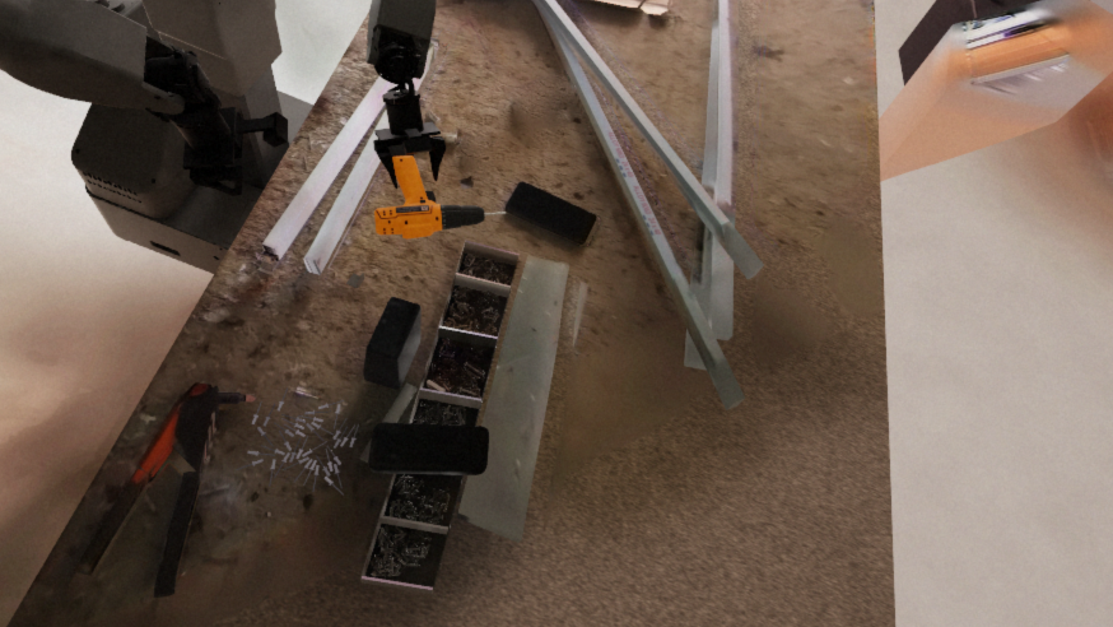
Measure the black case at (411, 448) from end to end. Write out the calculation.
Real span ~ 16.7 cm
Opposite edges: (370, 447), (487, 451)
Span in pixels = sqrt((487 - 370)**2 + (451 - 447)**2) = 117 px
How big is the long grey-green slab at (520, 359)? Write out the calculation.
Real span ~ 46.6 cm
Opposite edges: (489, 531), (540, 257)
Span in pixels = sqrt((540 - 489)**2 + (531 - 257)**2) = 279 px
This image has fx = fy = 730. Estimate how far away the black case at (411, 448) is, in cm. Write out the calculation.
Depth = focal length * real span / span in pixels = 730 * 16.7 / 117 = 104.2 cm
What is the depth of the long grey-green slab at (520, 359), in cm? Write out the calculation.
Depth = focal length * real span / span in pixels = 730 * 46.6 / 279 = 121.9 cm
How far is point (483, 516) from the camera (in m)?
1.068
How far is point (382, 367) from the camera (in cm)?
109.8
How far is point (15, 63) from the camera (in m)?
0.823
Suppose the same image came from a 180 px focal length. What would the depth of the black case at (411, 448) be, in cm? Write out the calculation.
Depth = focal length * real span / span in pixels = 180 * 16.7 / 117 = 25.7 cm
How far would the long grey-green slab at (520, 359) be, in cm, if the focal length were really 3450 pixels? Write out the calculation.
Depth = focal length * real span / span in pixels = 3450 * 46.6 / 279 = 576.2 cm
